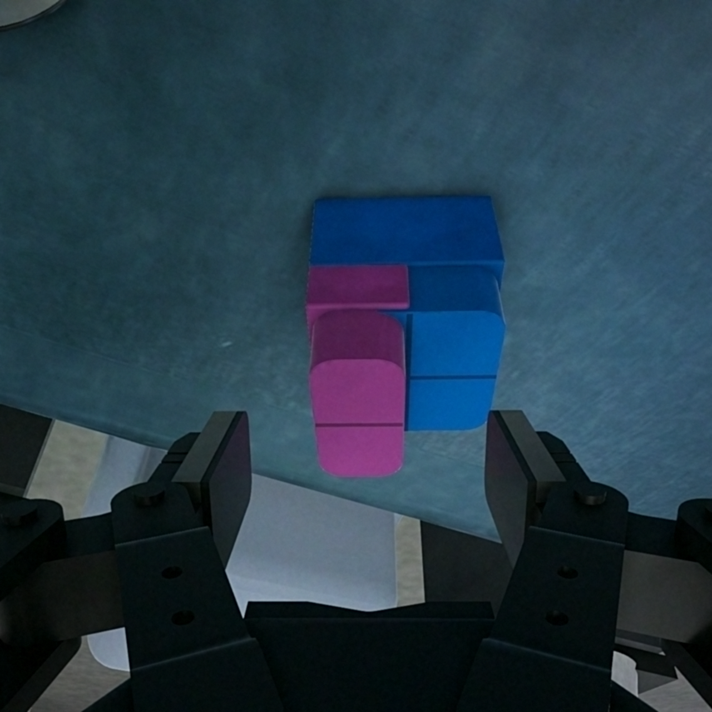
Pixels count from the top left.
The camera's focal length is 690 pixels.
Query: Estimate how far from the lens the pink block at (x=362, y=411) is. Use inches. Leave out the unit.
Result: 8
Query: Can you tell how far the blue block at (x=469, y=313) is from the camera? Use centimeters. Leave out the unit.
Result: 21
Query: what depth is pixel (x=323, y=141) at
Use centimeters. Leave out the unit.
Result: 23
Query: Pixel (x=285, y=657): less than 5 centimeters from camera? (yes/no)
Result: No.
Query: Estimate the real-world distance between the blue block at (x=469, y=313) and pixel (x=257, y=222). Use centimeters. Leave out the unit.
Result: 9
